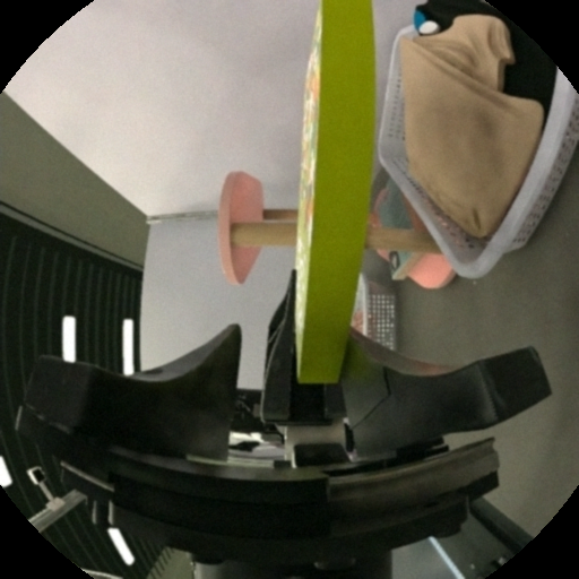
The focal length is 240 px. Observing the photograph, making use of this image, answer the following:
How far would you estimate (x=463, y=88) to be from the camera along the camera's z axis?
0.395ft

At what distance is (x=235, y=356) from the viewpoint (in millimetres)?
129

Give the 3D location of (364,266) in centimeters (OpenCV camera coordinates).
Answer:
(27.0, -8.3, 83.1)

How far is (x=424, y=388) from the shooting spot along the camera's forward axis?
1.92 inches

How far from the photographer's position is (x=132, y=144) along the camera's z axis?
474 millimetres

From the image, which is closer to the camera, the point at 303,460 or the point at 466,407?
the point at 466,407

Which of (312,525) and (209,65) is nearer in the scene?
(312,525)

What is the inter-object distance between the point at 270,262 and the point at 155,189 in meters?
0.536

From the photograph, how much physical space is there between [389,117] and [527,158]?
29.6cm

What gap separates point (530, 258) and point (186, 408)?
12.97 inches

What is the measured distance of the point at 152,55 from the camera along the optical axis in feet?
0.770

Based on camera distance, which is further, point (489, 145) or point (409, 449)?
point (489, 145)

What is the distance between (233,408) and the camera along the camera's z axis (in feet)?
0.380

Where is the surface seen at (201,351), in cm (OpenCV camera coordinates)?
(-3.7, 2.6, 9.4)

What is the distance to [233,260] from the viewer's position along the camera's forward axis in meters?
0.312

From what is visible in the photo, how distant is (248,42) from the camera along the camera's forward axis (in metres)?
0.249
